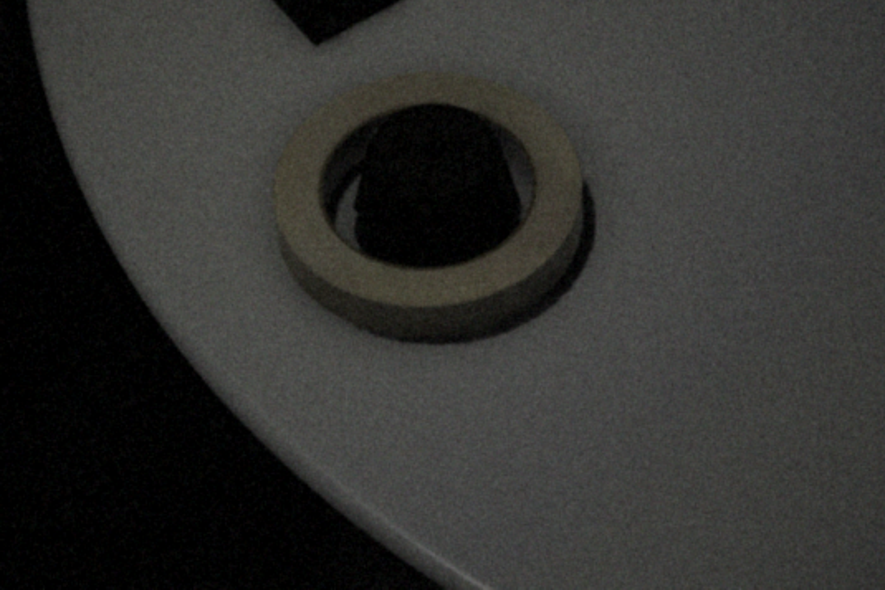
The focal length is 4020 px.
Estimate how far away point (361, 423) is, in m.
1.421
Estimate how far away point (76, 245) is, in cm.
287.3
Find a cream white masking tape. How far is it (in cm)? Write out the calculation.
Location: (449, 299)
Endpoints: (273, 204), (581, 204)
Span in the image = 581 - 273 = 308 px
Actual span: about 11.2 cm
Distance from the camera = focal length * actual span / span in the image = 4020 * 11.2 / 308 = 146.2 cm
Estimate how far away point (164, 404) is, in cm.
278.1
